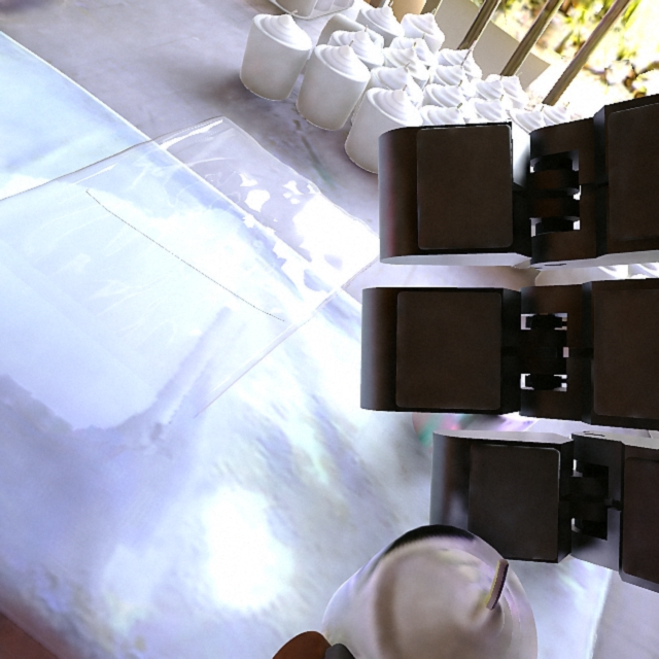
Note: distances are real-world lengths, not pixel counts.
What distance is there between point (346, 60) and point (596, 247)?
27.1 centimetres

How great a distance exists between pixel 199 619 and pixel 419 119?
0.295m

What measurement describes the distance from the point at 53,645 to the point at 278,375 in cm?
11.2

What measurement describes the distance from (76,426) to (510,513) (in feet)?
0.428

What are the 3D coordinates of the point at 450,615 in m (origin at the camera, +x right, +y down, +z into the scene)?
(0.023, 0.055, 0.110)

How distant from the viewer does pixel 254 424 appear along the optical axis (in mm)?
205

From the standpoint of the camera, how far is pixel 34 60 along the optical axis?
0.913ft

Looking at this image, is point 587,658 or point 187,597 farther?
point 587,658

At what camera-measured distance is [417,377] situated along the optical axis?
12.8 cm

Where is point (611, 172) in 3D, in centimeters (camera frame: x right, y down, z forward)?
(5.7, -3.2, 11.6)

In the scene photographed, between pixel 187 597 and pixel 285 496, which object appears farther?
pixel 285 496

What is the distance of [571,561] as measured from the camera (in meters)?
0.219

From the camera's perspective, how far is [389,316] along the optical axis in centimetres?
13.1

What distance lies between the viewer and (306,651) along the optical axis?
0.114 meters

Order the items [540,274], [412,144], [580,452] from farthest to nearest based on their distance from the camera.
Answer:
1. [540,274]
2. [580,452]
3. [412,144]

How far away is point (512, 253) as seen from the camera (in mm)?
124

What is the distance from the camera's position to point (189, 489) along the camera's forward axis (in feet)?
0.594
